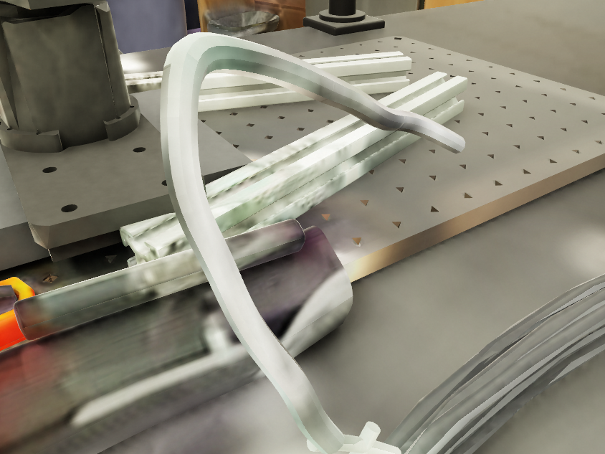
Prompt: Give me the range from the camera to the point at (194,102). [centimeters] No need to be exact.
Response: 7 centimeters.

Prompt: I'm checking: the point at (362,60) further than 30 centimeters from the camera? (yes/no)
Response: Yes.

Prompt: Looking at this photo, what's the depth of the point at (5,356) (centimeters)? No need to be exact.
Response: 15 centimeters.

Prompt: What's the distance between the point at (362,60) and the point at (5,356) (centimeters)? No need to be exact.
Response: 33 centimeters.

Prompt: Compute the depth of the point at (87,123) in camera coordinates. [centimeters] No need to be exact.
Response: 25 centimeters.

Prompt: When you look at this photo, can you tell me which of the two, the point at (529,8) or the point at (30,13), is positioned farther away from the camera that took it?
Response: The point at (529,8).

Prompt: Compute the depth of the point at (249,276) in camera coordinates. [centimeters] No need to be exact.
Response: 19 centimeters.

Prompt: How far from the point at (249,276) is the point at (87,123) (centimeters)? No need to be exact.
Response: 13 centimeters.

